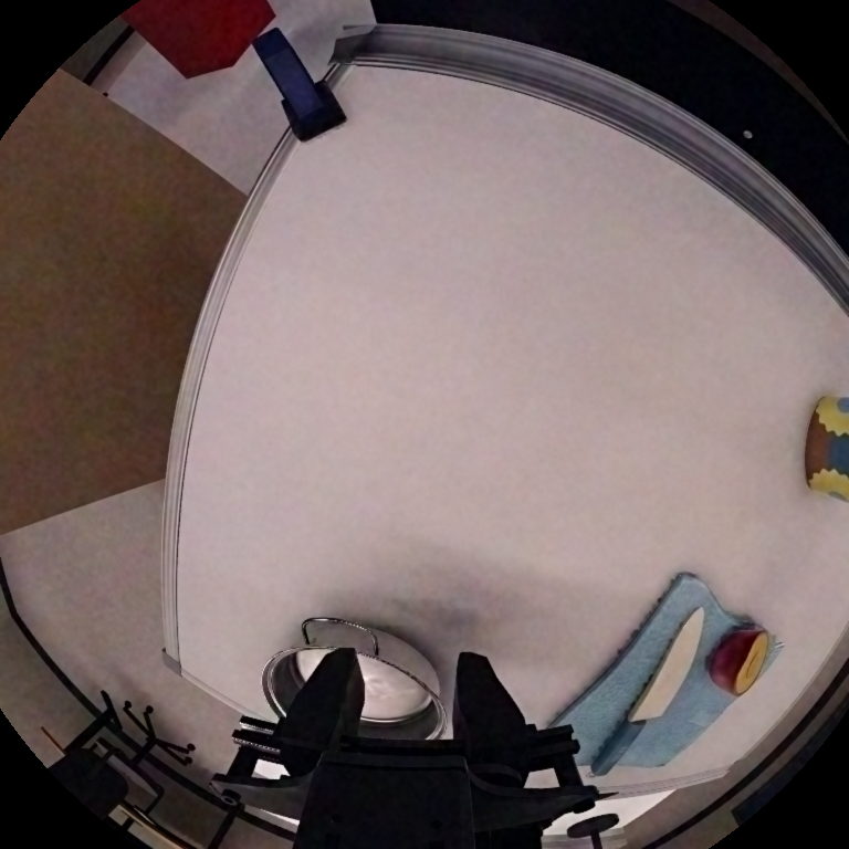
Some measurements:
Depth of the blue handled utensil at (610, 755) from the viewer, in centimetres? No need to be exact. Digits only.
13
In this picture, the blue handled utensil is left of the gripper or right?
right
What's the along-axis gap between the gripper tips and pixel (605, 160), in centimetres? No need to be exact. Digits only.
3
I need to know which of pixel (270, 578) and pixel (671, 709) is closer to the gripper fingertips.
pixel (270, 578)
Tell me whether the blue handled utensil is above or below the gripper axis in the wrist view, and how far. [centimetres] No need to be exact. Digits only. Positive means up.
-12
Figure out whether pixel (605, 160) lies left or right of the hand.
right
how about pixel (605, 160), up or down from the tool axis in the gripper cam?
up
